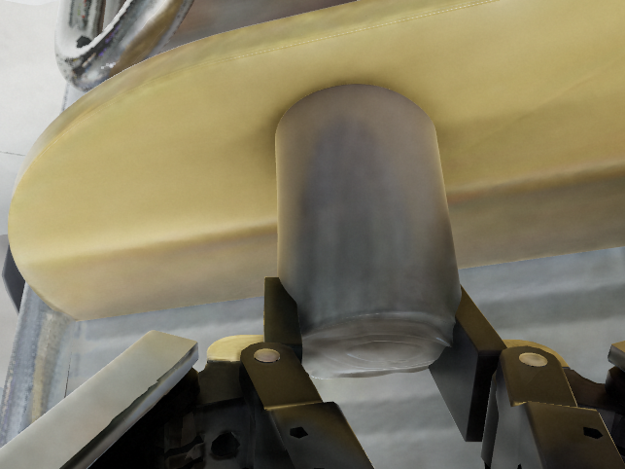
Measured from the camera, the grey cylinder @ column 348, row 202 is 15 centimetres away.
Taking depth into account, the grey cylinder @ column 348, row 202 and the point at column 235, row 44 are 5 centimetres apart.
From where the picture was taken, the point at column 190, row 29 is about 41 centimetres away.
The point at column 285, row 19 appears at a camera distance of 16 centimetres.
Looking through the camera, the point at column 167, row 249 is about 24 centimetres away.
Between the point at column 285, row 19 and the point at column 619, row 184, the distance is 12 centimetres.
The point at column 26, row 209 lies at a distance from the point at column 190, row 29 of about 23 centimetres.
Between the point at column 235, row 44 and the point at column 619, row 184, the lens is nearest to the point at column 235, row 44.
